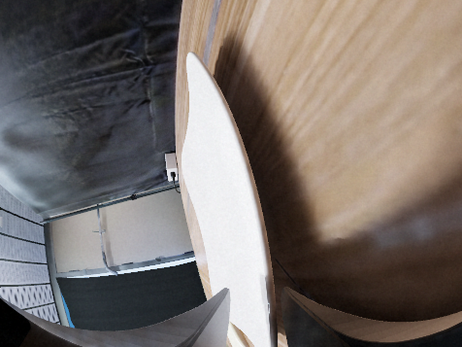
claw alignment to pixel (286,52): Right: 1 cm, up: 11 cm.
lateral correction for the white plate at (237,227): Left.
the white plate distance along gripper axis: 6 cm.
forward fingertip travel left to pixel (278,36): 3 cm.
